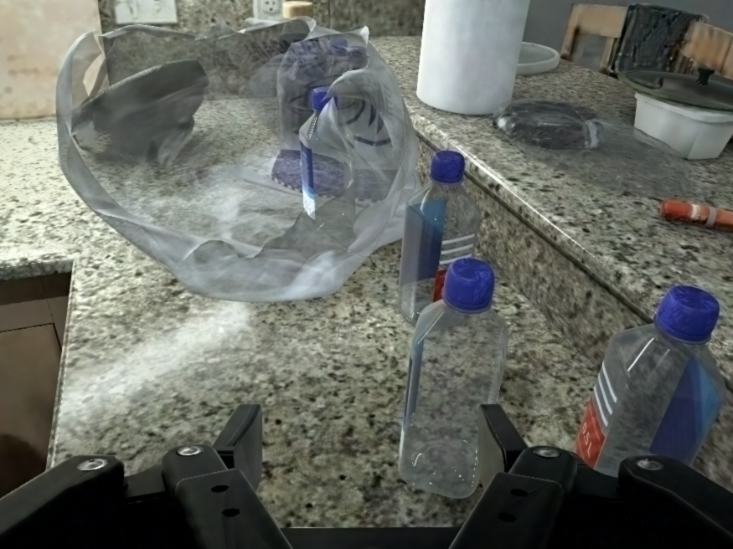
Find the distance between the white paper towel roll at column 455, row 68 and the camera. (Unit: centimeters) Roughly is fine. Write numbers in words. seventy-eight centimetres
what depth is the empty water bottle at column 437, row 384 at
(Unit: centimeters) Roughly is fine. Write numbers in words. thirty-seven centimetres
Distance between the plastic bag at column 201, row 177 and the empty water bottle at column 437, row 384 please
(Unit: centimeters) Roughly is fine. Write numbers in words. fifty-three centimetres
